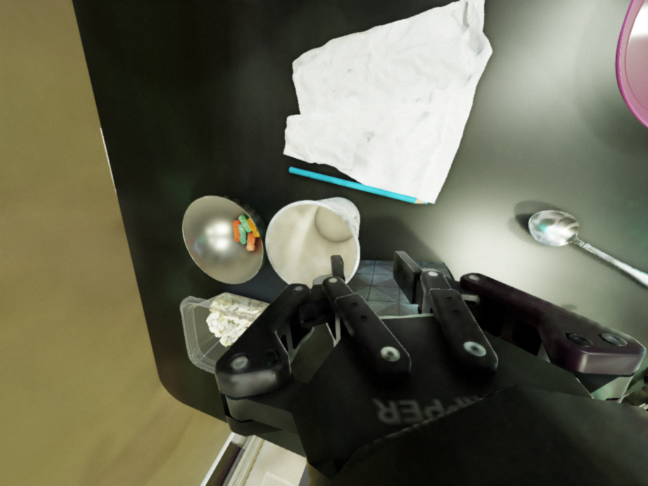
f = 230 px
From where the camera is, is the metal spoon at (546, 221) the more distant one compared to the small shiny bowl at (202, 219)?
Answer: nope
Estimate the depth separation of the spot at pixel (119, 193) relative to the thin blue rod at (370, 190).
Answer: 0.127 m
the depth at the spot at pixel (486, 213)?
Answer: 0.253 m
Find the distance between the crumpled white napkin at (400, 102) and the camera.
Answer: 0.236 m
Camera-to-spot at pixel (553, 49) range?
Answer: 0.196 m
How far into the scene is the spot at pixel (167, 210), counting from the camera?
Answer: 0.381 m
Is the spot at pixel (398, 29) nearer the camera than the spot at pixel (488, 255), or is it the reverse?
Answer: the spot at pixel (398, 29)
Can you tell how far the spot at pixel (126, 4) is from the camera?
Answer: 0.283 m
